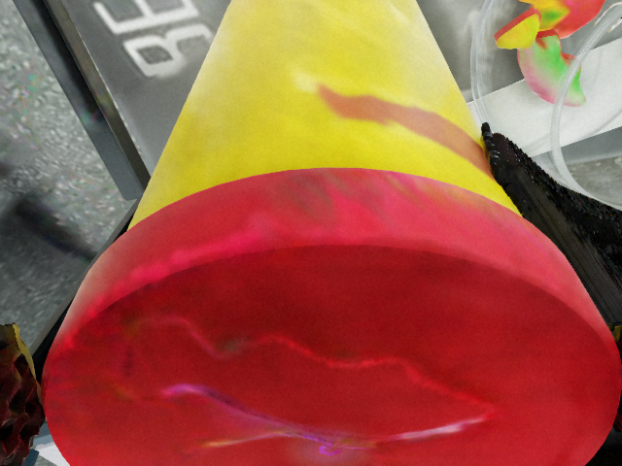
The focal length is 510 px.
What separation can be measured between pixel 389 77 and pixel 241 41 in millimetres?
44

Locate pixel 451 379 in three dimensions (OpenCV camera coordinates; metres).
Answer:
(0.019, 0.020, 0.068)

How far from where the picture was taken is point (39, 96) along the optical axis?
605mm

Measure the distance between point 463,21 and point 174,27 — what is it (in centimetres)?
11.0

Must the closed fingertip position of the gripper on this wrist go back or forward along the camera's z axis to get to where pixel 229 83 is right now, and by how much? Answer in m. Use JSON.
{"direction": "forward", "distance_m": 0.019}

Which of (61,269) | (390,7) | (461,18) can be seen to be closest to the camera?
(390,7)

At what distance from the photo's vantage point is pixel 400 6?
14.3 cm

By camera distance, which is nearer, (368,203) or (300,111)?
(368,203)

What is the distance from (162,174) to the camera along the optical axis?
0.290 ft

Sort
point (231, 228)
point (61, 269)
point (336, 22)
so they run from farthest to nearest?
1. point (61, 269)
2. point (336, 22)
3. point (231, 228)

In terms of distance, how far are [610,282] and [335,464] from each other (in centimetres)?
5.6

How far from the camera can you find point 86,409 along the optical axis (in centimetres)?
7.2

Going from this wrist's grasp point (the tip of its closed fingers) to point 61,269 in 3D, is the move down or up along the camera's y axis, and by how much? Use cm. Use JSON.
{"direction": "down", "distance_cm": 3.4}

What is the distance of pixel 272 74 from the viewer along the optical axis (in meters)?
0.096

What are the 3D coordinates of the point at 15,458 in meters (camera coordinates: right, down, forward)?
(-0.044, 0.034, 0.075)

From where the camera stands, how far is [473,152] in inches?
3.39

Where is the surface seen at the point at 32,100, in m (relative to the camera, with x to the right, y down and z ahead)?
(-0.333, -0.159, 0.608)

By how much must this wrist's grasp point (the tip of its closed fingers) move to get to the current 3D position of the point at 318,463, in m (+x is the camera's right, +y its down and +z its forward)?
(-0.001, 0.015, 0.000)

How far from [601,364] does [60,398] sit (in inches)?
2.87

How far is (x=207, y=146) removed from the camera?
0.083 meters

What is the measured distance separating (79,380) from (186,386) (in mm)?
14

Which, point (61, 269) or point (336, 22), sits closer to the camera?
point (336, 22)

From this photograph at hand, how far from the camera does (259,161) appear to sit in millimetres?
71

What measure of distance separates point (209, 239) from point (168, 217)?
0.034ft

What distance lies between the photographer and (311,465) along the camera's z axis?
8.3cm

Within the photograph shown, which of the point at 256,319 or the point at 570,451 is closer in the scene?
the point at 256,319

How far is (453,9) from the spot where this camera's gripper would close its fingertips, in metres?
0.160
